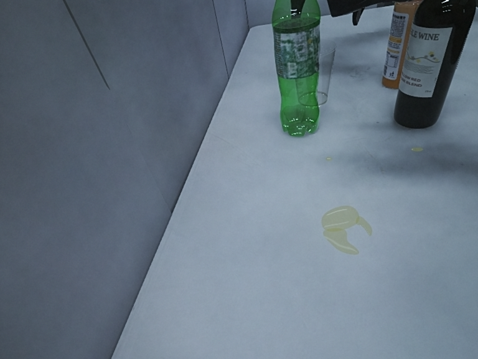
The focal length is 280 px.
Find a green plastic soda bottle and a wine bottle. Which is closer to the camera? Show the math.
Green plastic soda bottle: at (300, 61), depth ≈ 36.7 cm
Wine bottle: at (449, 22), depth ≈ 31.6 cm
Comparison: 31.6 < 36.7
Closer: wine bottle
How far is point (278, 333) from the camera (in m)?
0.248
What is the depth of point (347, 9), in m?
0.242
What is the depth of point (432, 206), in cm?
31.3
